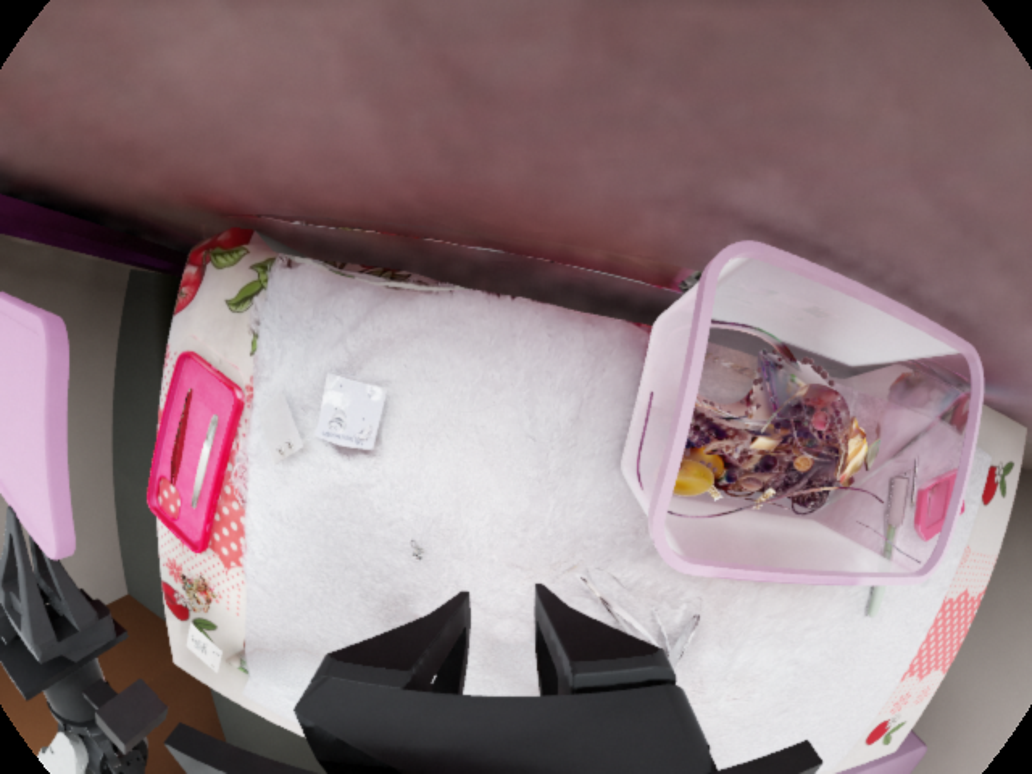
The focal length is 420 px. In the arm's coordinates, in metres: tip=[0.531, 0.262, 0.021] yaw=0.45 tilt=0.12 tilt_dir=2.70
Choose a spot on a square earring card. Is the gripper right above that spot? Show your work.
Square earring card: pixel (341, 424)
Where the gripper would land: (520, 514)
Offset right in the picture ~ -0.105 m
Offset up in the picture ~ 0.053 m
Picture right, in the arm's axes = (cos(yaw), sin(yaw)) = (cos(0.45), sin(0.45)) = (0.900, 0.435)
Picture up, in the arm's axes = (-sin(yaw), cos(yaw)) = (-0.435, 0.900)
Move = offset right * picture right + offset up * picture up = -0.105 * (0.900, 0.435) + 0.053 * (-0.435, 0.900) = (-0.118, 0.002) m
Target = tip + move = (0.531, 0.262) + (-0.118, 0.002) = (0.413, 0.264) m
Length of the move = sqrt((-0.118)**2 + 0.002**2) = 0.118 m
Lined up (within 0.02 m)? 0.118 >= 0.02, so no
